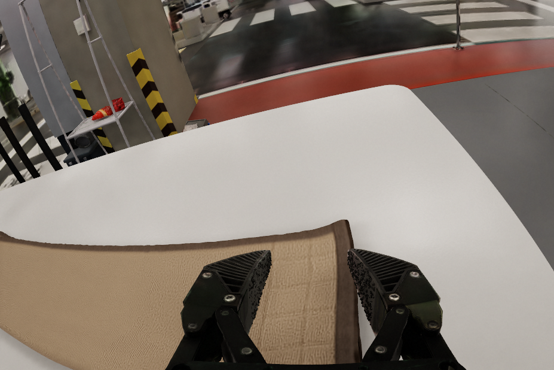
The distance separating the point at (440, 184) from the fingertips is nineteen centimetres.
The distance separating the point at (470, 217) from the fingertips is eighteen centimetres.
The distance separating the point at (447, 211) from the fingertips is sixteen centimetres.
